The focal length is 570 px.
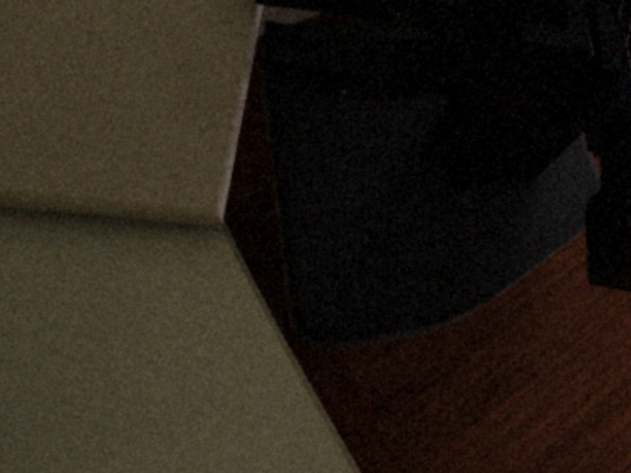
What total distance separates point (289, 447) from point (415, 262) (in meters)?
0.687

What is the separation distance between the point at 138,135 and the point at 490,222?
2.534 feet

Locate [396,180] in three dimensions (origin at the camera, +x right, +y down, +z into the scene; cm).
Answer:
(13.8, -9.5, 94.8)

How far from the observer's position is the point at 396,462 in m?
1.083

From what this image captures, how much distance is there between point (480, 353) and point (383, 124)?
19.88 inches

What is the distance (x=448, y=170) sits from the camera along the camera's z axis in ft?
3.148

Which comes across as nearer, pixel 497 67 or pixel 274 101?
pixel 497 67

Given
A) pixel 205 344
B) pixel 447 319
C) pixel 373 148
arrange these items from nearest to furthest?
pixel 205 344 < pixel 447 319 < pixel 373 148

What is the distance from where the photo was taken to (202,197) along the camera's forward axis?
0.822ft

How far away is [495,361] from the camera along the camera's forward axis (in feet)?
3.738

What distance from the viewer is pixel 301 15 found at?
4.163 feet

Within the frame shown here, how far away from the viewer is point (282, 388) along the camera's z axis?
25.0 centimetres

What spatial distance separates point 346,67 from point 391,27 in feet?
2.640

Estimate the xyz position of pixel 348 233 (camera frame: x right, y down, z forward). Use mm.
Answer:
(56, -7, 917)

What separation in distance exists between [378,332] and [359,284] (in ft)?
0.253

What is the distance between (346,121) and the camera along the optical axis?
3.199ft

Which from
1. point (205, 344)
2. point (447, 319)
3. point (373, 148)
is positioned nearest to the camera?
point (205, 344)

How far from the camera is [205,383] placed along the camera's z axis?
0.250m

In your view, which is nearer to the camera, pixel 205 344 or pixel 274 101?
pixel 205 344

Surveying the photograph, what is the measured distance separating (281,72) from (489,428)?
974 millimetres

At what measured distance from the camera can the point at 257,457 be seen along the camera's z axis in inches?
9.57

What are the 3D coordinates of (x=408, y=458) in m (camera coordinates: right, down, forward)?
(0.177, 0.395, 1.085)

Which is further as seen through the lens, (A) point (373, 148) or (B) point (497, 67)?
(A) point (373, 148)
